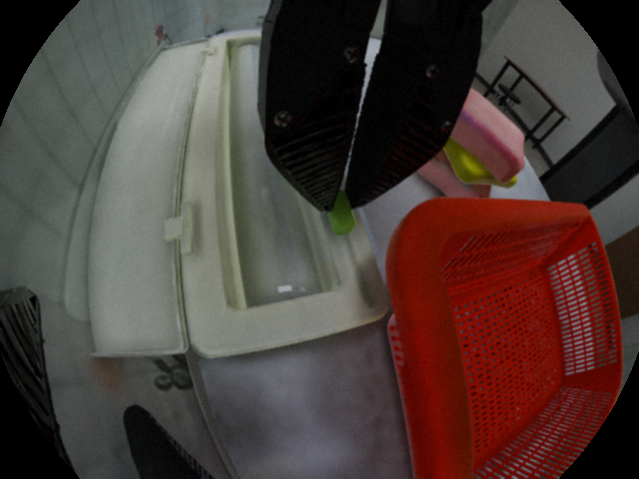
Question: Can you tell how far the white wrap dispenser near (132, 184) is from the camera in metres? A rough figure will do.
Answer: Around 0.10 metres

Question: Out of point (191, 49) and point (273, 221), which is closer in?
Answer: Point (273, 221)

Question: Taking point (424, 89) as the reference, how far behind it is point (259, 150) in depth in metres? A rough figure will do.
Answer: Around 0.08 metres

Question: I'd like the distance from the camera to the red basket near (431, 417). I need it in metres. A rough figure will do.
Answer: Around 0.05 metres

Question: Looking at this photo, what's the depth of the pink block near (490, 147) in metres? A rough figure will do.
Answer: Around 0.16 metres

